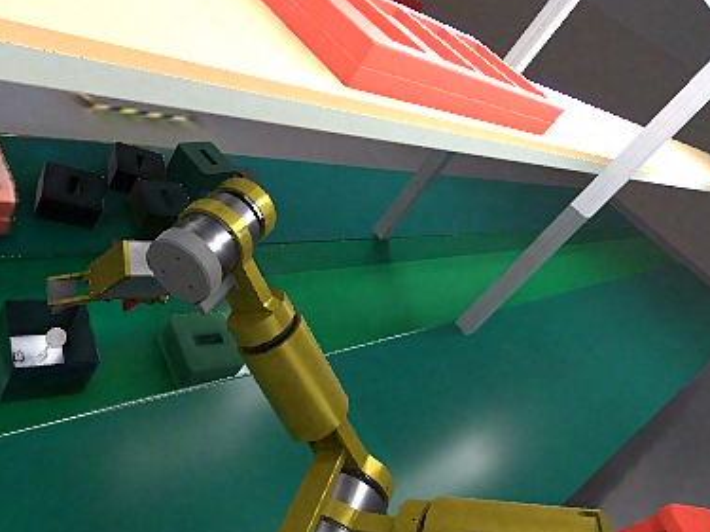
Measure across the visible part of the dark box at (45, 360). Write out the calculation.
Real size ≈ 12.9 cm
Edge pixels: (38, 299), (50, 397)
Size in the image = √((50 − 38)² + (397 − 299)²) = 99 px
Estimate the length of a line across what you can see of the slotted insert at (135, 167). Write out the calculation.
Real size ≈ 11.3 cm
Edge pixels: (107, 167), (164, 167)
Size in the image = 164 − 107 = 57 px
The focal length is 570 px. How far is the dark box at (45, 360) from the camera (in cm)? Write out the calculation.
Distance from the camera = focal length × real size ÷ size in the image = 570 × 12.9 ÷ 99 = 74.3 cm
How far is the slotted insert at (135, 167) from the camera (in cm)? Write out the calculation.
Distance from the camera = focal length × real size ÷ size in the image = 570 × 11.3 ÷ 57 = 113.0 cm
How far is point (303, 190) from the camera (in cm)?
156.5
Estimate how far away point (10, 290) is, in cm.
84.5
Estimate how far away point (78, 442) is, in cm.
71.1
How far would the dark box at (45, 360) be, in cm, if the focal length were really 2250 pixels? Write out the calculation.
Distance from the camera = focal length × real size ÷ size in the image = 2250 × 12.9 ÷ 99 = 293.2 cm
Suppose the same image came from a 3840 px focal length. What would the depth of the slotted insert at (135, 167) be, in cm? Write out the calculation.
Distance from the camera = focal length × real size ÷ size in the image = 3840 × 11.3 ÷ 57 = 761.3 cm
